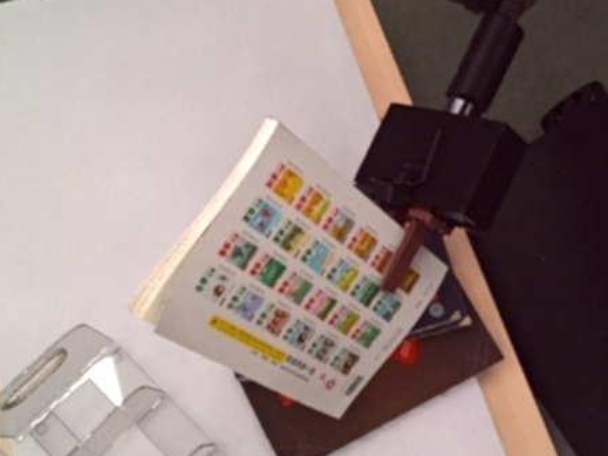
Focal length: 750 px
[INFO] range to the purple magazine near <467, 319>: 83.0 cm
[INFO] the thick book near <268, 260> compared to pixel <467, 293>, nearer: The thick book near <268, 260>
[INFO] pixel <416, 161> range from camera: 68.8 cm
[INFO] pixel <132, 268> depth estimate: 85.4 cm
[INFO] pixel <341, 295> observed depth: 66.3 cm
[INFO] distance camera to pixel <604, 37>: 175.5 cm
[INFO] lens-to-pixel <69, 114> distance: 90.9 cm
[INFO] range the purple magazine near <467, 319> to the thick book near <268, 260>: 31.7 cm
